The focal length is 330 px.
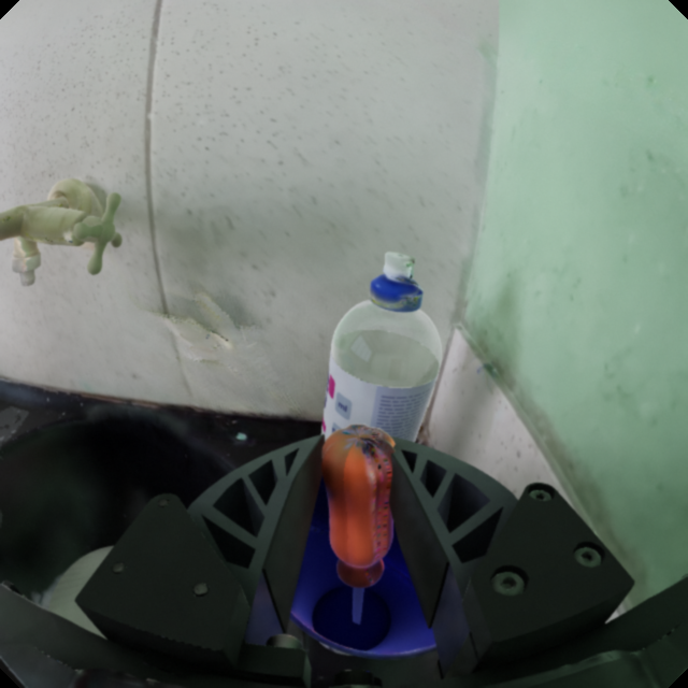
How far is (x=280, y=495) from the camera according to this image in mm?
69

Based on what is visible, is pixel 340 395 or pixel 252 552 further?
pixel 340 395

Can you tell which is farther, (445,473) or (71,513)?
(71,513)

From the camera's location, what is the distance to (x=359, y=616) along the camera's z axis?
150 mm

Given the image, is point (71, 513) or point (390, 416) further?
point (71, 513)

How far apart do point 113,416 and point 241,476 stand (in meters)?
0.393

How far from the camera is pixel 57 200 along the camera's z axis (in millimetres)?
189

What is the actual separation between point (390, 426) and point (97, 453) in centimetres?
42.0

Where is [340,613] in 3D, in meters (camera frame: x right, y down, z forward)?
(-0.003, 0.204, 0.188)

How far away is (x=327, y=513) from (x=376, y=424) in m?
0.056

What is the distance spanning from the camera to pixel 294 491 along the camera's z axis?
72 millimetres

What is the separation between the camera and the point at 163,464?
1.174 feet

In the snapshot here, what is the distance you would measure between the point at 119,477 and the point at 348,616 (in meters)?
0.359

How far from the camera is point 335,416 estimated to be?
0.615 feet

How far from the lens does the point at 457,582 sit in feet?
0.136

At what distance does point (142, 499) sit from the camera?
1.170ft

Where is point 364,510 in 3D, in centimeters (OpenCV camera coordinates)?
(0.6, 5.1, 9.2)
